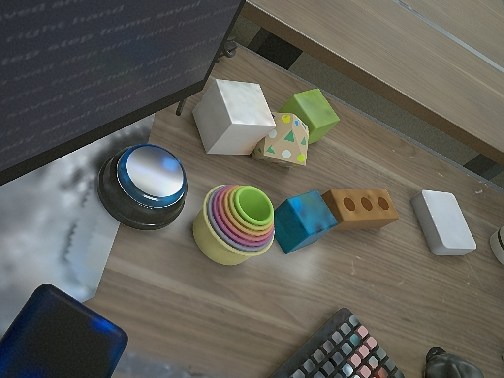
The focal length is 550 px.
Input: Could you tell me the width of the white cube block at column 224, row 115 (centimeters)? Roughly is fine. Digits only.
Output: 9
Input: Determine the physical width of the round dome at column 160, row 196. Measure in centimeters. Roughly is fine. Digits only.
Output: 9
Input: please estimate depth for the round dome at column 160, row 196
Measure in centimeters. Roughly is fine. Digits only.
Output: 52
